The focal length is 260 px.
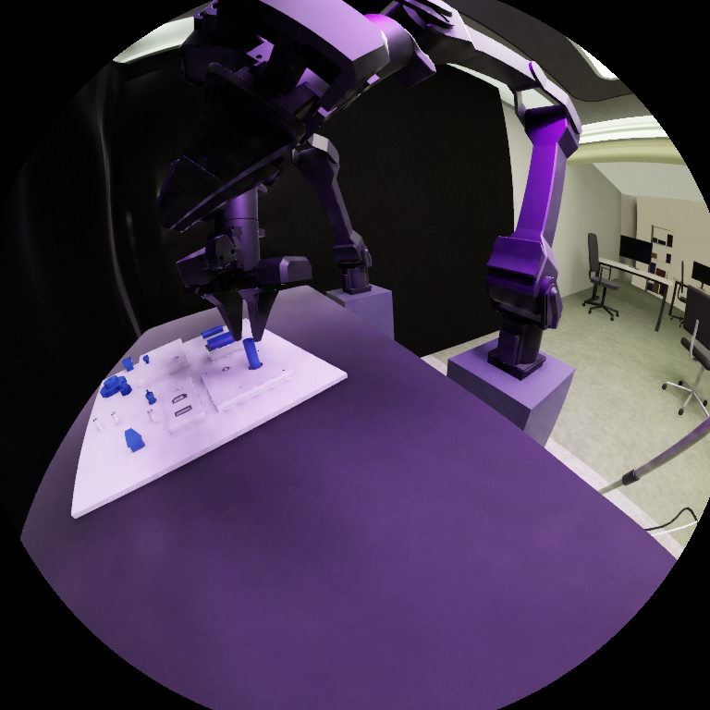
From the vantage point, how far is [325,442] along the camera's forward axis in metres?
0.235

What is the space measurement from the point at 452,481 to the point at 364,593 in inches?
4.24

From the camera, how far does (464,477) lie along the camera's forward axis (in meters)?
0.181

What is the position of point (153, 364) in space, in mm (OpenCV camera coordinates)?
(-370, 18, 387)

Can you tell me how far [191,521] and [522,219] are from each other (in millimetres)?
450

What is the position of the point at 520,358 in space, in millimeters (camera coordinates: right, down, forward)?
(206, 4, 283)

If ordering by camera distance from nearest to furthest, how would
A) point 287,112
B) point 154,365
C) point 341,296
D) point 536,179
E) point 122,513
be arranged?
point 287,112, point 122,513, point 536,179, point 154,365, point 341,296

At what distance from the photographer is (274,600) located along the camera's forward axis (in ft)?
0.351

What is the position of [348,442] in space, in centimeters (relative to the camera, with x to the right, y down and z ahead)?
(-0.6, 8.0, 23.3)

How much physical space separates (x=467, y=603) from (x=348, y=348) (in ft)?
1.157

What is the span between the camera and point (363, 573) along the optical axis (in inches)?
4.90

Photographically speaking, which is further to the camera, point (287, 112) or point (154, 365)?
point (154, 365)

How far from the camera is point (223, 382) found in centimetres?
32.0

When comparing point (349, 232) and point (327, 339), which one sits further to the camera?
point (349, 232)

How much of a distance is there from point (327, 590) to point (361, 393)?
210 mm

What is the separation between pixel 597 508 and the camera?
116mm

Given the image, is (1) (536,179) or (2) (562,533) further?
(1) (536,179)

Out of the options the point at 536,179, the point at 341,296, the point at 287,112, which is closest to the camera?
the point at 287,112

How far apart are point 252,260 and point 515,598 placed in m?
0.393

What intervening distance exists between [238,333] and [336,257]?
0.391 metres

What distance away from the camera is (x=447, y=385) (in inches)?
11.47

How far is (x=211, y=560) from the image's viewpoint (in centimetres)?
12.8

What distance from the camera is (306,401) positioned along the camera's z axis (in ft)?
0.965
